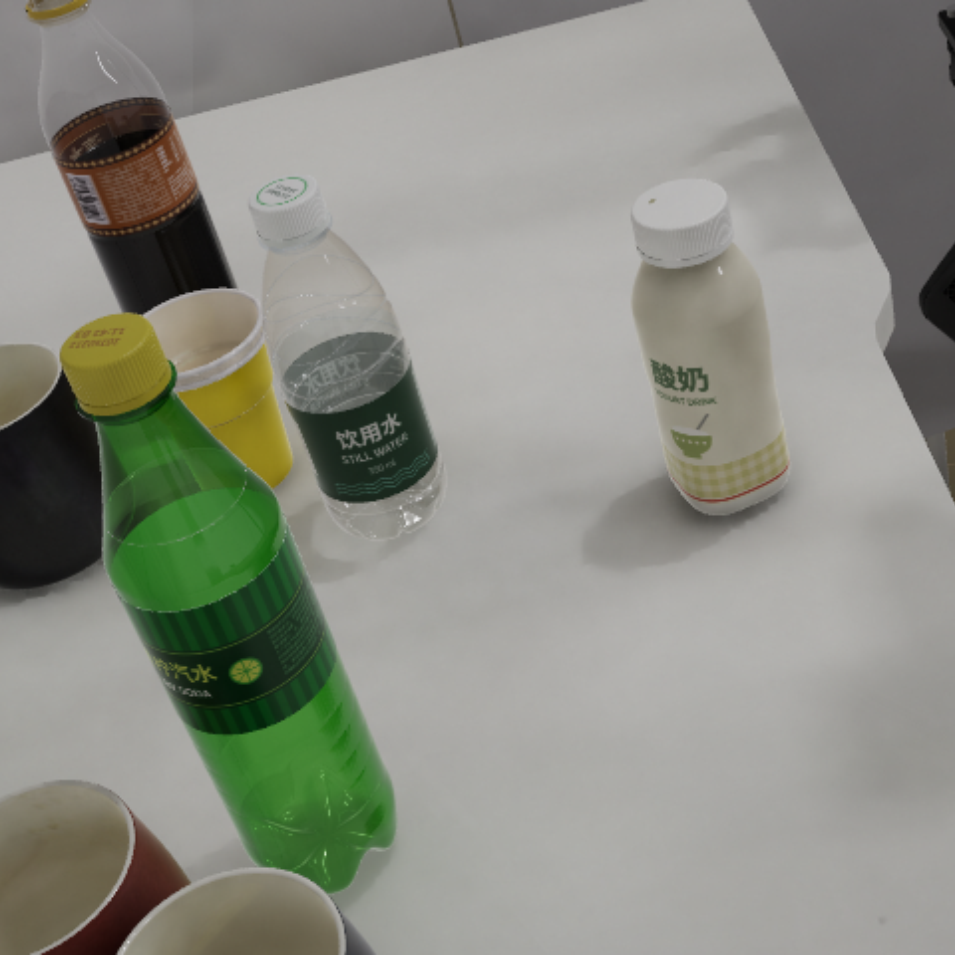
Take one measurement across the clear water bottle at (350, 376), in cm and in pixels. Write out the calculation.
Actual size ≈ 5.9 cm
Opposite edges: (284, 399), (409, 357)
Size in pixels = √((409 − 284)² + (399 − 357)²) = 132 px
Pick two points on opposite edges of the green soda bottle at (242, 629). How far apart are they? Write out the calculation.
Actual size ≈ 6.0 cm
Opposite edges: (153, 666), (317, 599)
Size in pixels = √((317 − 153)² + (666 − 599)²) = 177 px
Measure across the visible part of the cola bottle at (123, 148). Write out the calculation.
Actual size ≈ 6.2 cm
Opposite edges: (59, 173), (176, 128)
Size in pixels = √((176 − 59)² + (173 − 128)²) = 125 px
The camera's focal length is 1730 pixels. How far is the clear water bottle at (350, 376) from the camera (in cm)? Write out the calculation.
Distance = focal length × actual size / size in pixels = 1730 × 5.9 / 132 = 77.3 cm
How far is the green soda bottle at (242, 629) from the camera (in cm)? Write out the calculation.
Distance = focal length × actual size / size in pixels = 1730 × 6.0 / 177 = 58.6 cm
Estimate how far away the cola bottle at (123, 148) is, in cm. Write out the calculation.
Distance = focal length × actual size / size in pixels = 1730 × 6.2 / 125 = 85.8 cm
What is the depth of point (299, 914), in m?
0.57
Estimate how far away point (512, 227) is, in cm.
101.3
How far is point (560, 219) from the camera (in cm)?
100.8
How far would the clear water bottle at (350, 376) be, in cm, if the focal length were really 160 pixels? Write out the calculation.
Distance = focal length × actual size / size in pixels = 160 × 5.9 / 132 = 7.2 cm
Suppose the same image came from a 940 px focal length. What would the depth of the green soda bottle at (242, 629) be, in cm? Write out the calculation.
Distance = focal length × actual size / size in pixels = 940 × 6.0 / 177 = 31.9 cm
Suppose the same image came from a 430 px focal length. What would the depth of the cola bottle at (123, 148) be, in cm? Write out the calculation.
Distance = focal length × actual size / size in pixels = 430 × 6.2 / 125 = 21.3 cm
